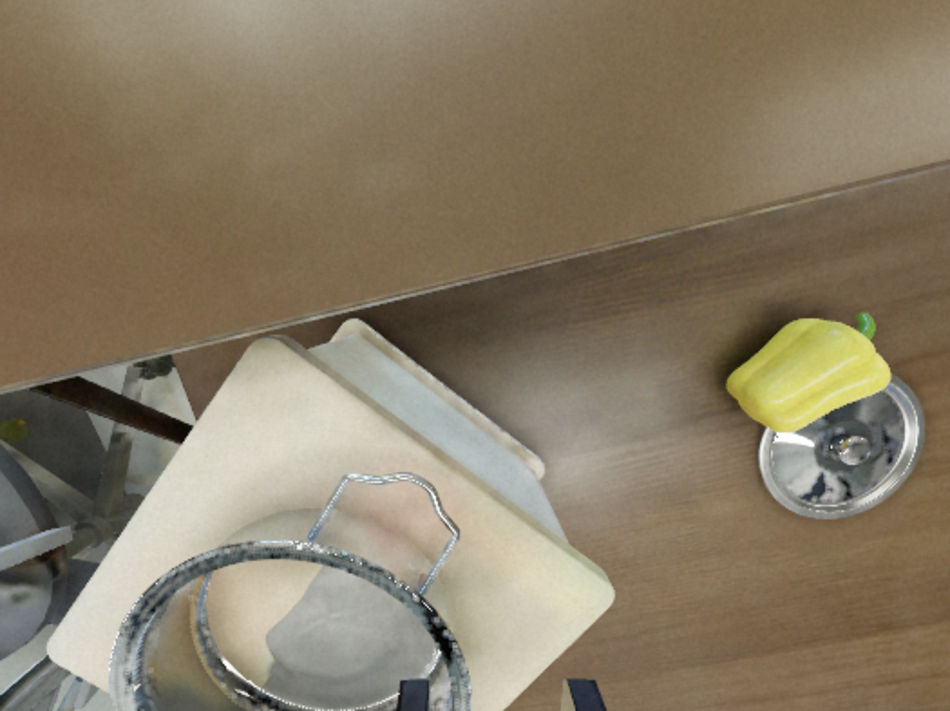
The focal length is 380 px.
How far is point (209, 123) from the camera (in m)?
0.089
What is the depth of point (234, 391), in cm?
11.8
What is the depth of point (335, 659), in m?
0.138
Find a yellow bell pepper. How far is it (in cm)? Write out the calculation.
Location: (802, 379)
Edges: (786, 326), (827, 412)
Span in pixels = √((827 − 786)² + (412 − 326)²) = 95 px
Actual span ≈ 4.9 cm
Distance = focal length × actual span / span in pixels = 380 × 4.9 / 95 = 19.6 cm
